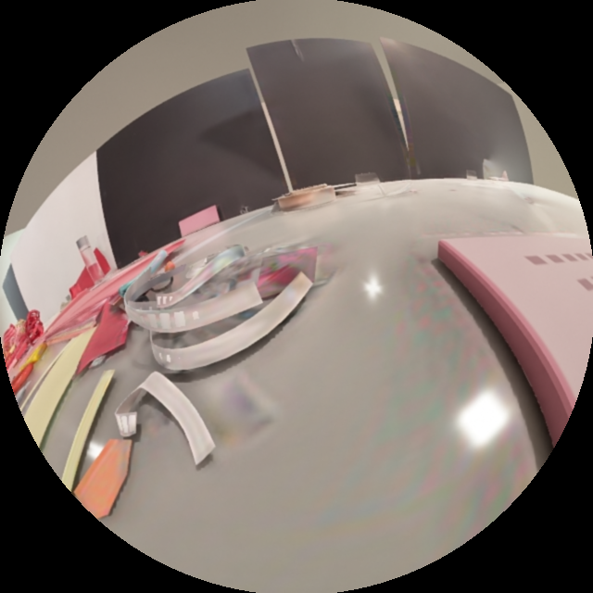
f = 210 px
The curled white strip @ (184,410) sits 4.5 centimeters from the camera.
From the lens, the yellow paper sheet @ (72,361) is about 8.8 centimeters away.
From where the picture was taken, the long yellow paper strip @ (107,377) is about 6.5 centimeters away.
